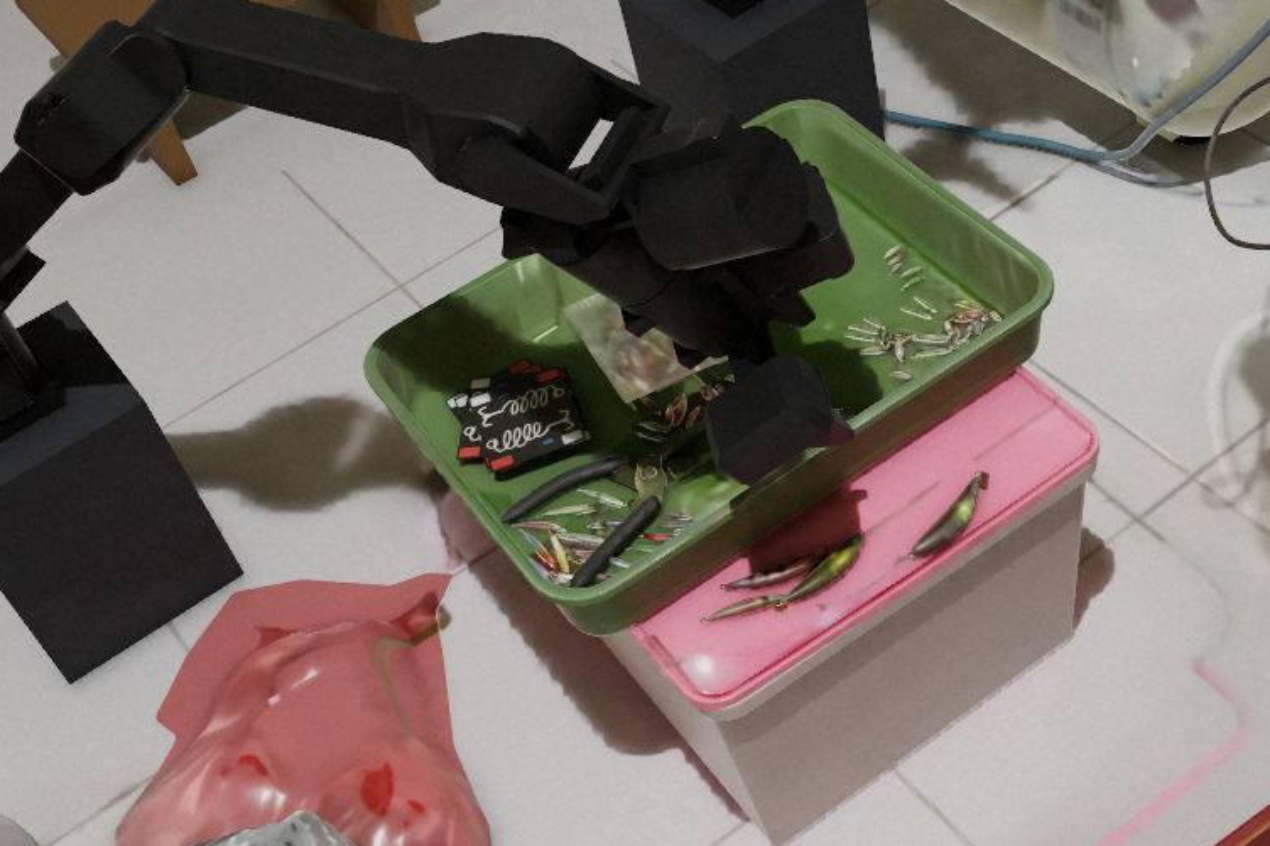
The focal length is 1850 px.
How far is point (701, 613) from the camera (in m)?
1.02
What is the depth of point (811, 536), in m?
1.05
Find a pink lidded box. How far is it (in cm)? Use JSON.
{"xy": [843, 730], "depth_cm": 108.2}
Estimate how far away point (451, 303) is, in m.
1.16
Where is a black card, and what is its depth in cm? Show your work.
Position in the image: (507, 419)
Opposite edges: (479, 435), (572, 402)
Size in pixels = √((572 - 479)² + (435 - 402)²) = 99 px
Actual size ≈ 5.9 cm
Depth = focal length × actual size / size in pixels = 1850 × 5.9 / 99 = 110.3 cm
